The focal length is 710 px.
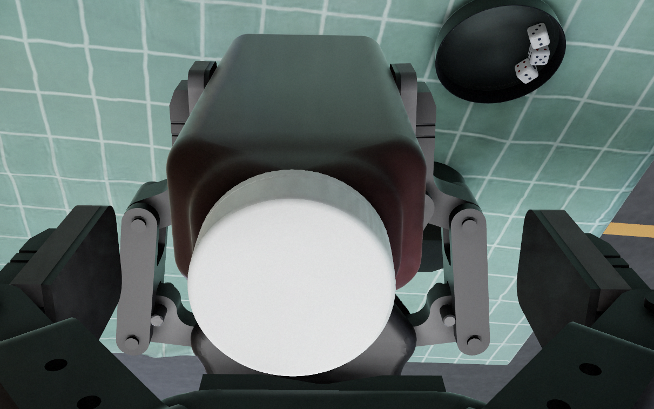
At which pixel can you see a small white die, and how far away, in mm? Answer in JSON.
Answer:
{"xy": [523, 71], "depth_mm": 473}

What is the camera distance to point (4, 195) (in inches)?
23.58

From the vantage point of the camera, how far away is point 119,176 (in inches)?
22.82

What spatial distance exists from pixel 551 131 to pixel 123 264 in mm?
386

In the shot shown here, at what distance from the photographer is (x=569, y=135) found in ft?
1.783

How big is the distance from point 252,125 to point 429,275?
0.557 metres

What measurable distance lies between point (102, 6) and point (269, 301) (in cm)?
36.5

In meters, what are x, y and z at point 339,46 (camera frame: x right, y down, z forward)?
(0.005, -0.056, 0.253)

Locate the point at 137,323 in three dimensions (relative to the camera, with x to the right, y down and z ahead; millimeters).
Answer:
(-68, 43, 256)

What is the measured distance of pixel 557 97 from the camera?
0.510 meters

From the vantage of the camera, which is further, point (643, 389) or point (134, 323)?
point (134, 323)

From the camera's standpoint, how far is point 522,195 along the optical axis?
1.984 ft

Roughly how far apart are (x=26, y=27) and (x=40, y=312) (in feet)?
1.343

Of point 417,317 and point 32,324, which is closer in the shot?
point 32,324

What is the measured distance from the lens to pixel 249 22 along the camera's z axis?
45.7 cm

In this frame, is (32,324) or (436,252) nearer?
(32,324)

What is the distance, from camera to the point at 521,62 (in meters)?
0.478

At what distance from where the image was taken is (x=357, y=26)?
46.2cm
